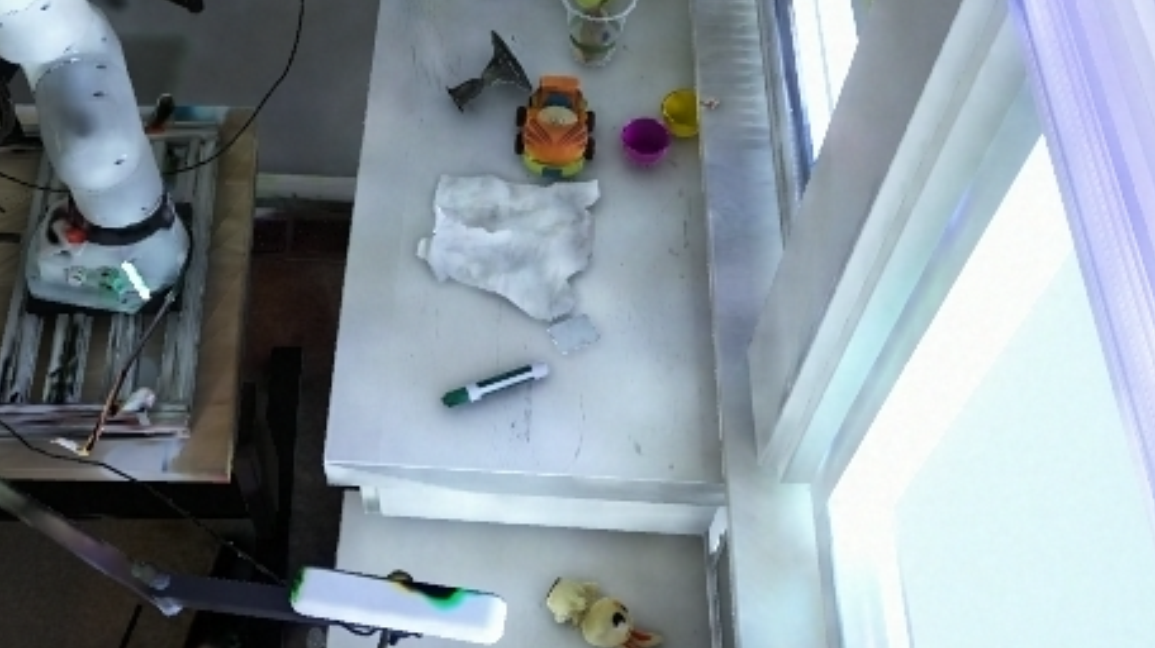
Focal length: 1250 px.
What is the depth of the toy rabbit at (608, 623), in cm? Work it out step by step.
True size ≈ 12.3 cm
Opposite edges: (552, 586), (644, 647)
Size in pixels = sqrt((644 - 552)^2 + (647 - 586)^2) = 110 px
Depth = focal length * true size / size in pixels = 1250 * 12.3 / 110 = 139.8 cm
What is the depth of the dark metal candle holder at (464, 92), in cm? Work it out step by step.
True size ≈ 9.5 cm
Opposite edges: (453, 100), (516, 58)
Size in pixels = sqrt((516 - 453)^2 + (100 - 58)^2) = 76 px
Depth = focal length * true size / size in pixels = 1250 * 9.5 / 76 = 156.2 cm
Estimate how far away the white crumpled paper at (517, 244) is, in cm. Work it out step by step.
True size ≈ 19.5 cm
Opposite edges: (428, 235), (592, 252)
Size in pixels = sqrt((592 - 428)^2 + (252 - 235)^2) = 165 px
Depth = focal length * true size / size in pixels = 1250 * 19.5 / 165 = 147.7 cm
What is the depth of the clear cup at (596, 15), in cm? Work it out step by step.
True size ≈ 8.4 cm
Opposite edges: (562, 0), (622, 27)
Size in pixels = sqrt((622 - 562)^2 + (27 - 0)^2) = 66 px
Depth = focal length * true size / size in pixels = 1250 * 8.4 / 66 = 159.1 cm
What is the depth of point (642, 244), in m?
1.477
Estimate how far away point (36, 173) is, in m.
1.856
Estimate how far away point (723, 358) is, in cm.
130.3
